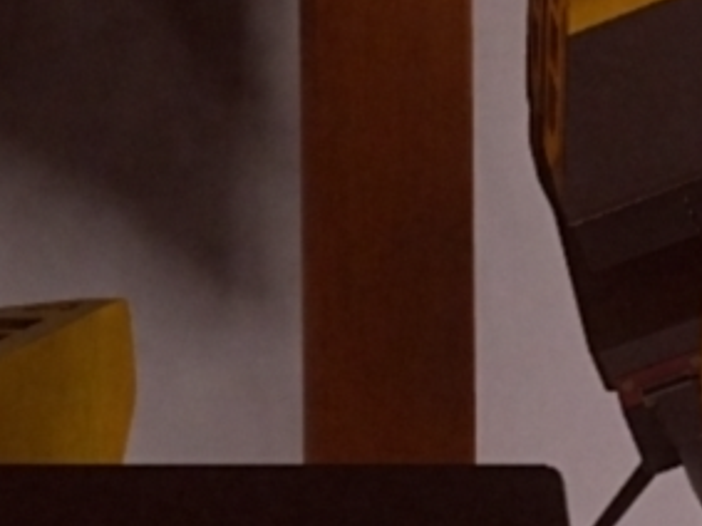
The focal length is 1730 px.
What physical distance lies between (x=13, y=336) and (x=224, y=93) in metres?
0.20

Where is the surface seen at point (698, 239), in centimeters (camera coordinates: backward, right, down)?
(-31.4, 6.4, -0.4)

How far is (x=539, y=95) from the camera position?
1.042 ft

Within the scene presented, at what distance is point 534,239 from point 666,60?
257 mm

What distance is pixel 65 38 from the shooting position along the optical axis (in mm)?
325

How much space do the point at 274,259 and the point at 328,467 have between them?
26.7 cm

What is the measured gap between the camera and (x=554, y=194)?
0.33 metres

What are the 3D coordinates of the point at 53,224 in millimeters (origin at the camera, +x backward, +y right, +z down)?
(-327, -56, -7)

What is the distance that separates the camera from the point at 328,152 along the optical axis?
0.21 metres

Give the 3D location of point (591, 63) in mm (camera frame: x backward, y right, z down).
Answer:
(-274, 39, -32)

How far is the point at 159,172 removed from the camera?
1.166ft

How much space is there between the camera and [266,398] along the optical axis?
1.312 feet

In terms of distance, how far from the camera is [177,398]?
368mm

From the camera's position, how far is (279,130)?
0.39 metres

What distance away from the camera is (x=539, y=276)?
0.54 m

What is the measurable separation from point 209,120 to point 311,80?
160mm
